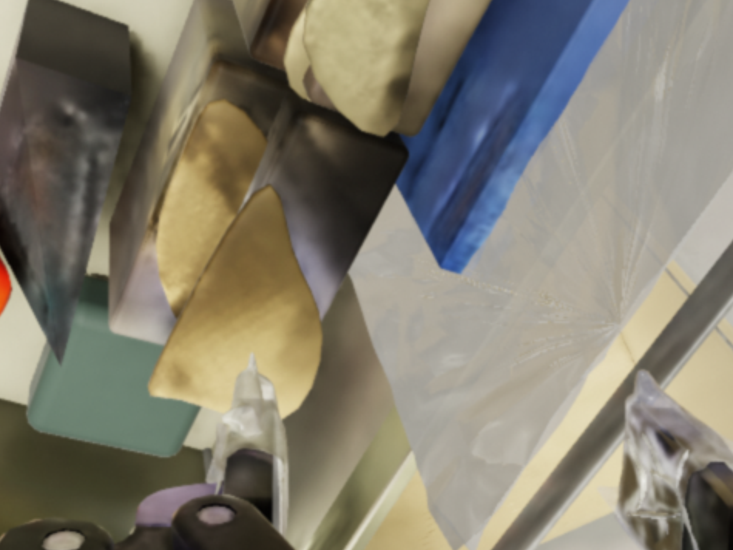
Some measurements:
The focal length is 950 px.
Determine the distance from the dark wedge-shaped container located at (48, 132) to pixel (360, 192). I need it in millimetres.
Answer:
117 millimetres.
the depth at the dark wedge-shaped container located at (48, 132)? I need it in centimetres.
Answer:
33.9 centimetres.
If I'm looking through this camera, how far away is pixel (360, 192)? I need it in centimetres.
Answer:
35.9 centimetres.
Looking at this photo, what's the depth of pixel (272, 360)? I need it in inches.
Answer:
15.0 inches.
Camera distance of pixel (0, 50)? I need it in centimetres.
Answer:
41.1 centimetres.
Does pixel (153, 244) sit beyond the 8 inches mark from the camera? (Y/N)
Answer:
Y.
